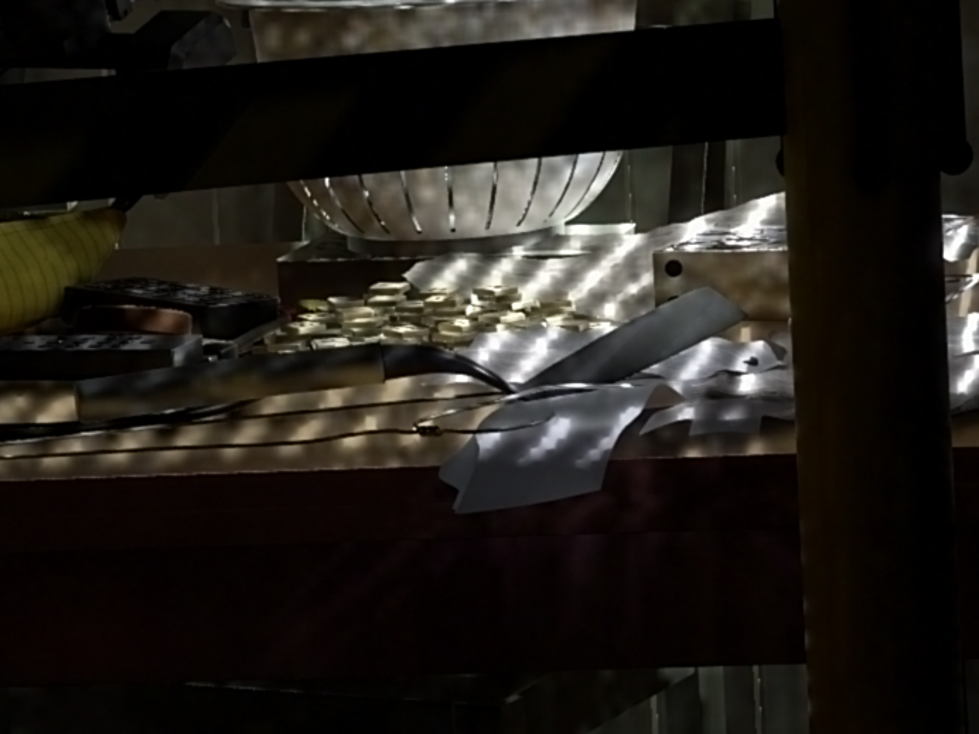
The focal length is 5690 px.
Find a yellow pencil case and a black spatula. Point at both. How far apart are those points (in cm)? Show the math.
Yellow pencil case: pixel (7, 290), depth ≈ 324.6 cm
Black spatula: pixel (279, 376), depth ≈ 287.7 cm
Difference in the image plane ≈ 14.7 cm
Depth difference = 324.6 - 287.7 = 36.9 cm
Total distance = sqrt(difference in the image plane^2 + depth difference^2) = sqrt(14.7^2 + 36.9^2) = 39.7 cm
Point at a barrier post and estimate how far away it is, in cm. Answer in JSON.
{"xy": [880, 357], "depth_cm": 224.9}
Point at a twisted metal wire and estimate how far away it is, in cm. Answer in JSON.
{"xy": [423, 429], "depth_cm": 274.8}
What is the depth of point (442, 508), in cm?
271.9
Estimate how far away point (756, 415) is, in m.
2.73
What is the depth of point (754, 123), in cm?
225.4
